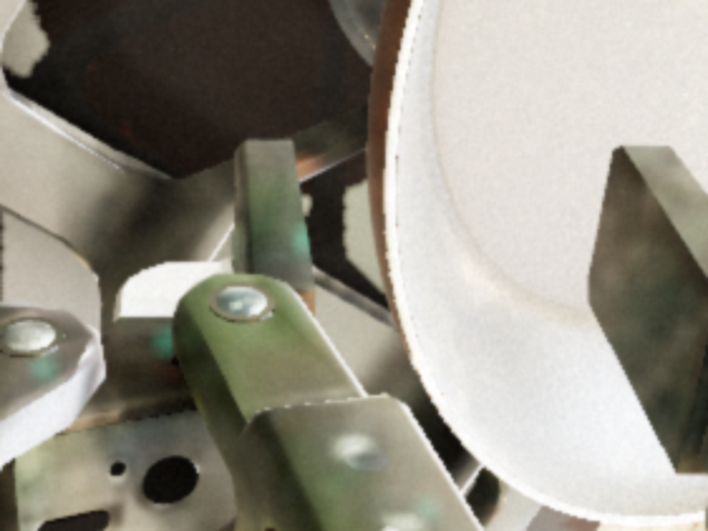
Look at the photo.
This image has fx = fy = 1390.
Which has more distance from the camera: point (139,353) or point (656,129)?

Point (656,129)

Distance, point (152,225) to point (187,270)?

140 mm

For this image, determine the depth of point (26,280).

312 mm

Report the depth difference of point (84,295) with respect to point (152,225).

47 mm

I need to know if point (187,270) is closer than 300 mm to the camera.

Yep

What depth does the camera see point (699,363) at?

139 mm

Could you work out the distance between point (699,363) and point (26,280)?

204 mm

